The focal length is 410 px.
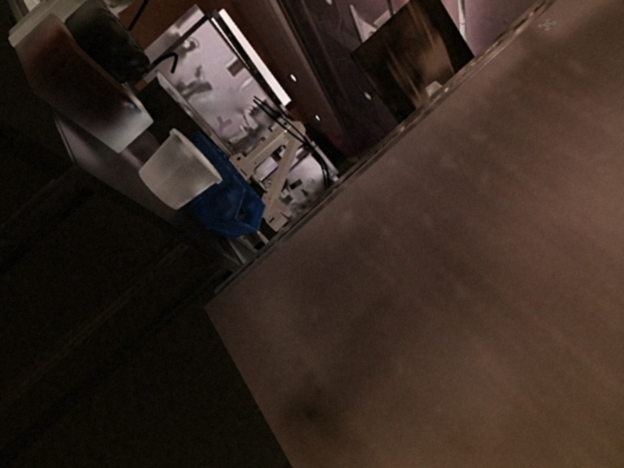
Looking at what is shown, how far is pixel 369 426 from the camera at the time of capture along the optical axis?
639 mm

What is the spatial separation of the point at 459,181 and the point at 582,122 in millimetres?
223

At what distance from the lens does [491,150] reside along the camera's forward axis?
2.452 feet

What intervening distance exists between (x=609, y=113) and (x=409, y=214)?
0.371 m

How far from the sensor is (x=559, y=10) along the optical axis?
813 mm

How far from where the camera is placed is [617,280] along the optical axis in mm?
594

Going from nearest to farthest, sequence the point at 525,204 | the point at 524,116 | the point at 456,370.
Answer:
the point at 456,370 < the point at 525,204 < the point at 524,116

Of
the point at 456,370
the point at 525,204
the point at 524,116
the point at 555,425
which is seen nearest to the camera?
the point at 555,425

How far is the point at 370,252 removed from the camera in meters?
0.755

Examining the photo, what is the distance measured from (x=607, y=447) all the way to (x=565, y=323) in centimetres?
15.9

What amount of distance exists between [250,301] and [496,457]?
47.9cm

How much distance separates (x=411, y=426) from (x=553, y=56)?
28.10 inches

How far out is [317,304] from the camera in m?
0.753

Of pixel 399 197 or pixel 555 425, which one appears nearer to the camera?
pixel 555 425

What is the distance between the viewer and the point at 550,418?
1.835 feet

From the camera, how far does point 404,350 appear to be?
66.4 centimetres

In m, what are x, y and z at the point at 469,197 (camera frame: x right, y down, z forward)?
(0.278, -0.064, 0.727)

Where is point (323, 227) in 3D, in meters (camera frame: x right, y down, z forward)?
(0.023, -0.012, 0.814)

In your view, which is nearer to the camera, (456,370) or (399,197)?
(456,370)

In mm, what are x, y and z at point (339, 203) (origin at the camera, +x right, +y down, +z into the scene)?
(54, -61, 824)

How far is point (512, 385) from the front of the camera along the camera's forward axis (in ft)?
1.938

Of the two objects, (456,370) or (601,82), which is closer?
(456,370)

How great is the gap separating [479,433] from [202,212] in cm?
62.6
